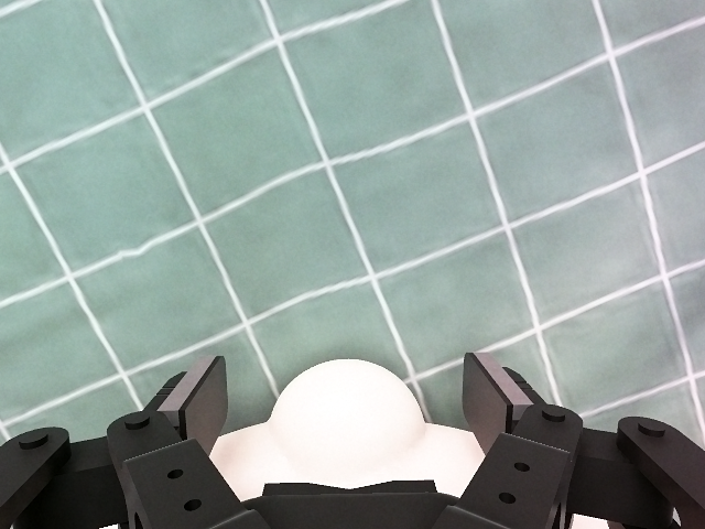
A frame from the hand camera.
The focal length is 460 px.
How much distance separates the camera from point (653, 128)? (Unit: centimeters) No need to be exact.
roughly 15 cm

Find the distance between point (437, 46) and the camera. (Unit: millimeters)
roughly 141 mm

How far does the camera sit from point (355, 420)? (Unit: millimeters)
roughly 138 mm

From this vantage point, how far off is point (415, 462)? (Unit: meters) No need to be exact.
roughly 0.14 m

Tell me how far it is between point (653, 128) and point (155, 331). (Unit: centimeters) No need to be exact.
roughly 18 cm

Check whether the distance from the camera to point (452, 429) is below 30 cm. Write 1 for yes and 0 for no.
1

